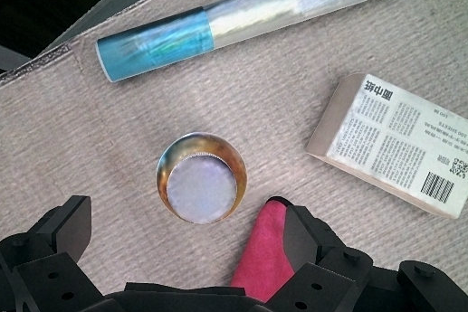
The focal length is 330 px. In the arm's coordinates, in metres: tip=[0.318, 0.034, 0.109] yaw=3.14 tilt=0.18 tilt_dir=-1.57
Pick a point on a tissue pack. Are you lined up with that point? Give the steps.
Tissue pack: pixel (396, 130)
Going straight down, the gripper lands at: (189, 199)
Gap right in the image: about 0.184 m
Gap up in the image: about 0.046 m
Image right, in the arm's axes = (cos(yaw), sin(yaw)) = (cos(3.14), sin(3.14)) = (-1.000, 0.002)
Image up, in the arm's axes = (-sin(yaw), cos(yaw)) = (-0.002, -1.000)
Move = gap right * image right + gap up * image up = 0.184 * (-1.000, 0.002) + 0.046 * (-0.002, -1.000) = (-0.184, -0.046) m
Target = tip + move = (0.318, 0.034) + (-0.184, -0.046) = (0.134, -0.012) m
Length of the move = sqrt((-0.184)^2 + (-0.046)^2) = 0.190 m
Lined up (within 0.02 m)? 0.190 >= 0.02, so no
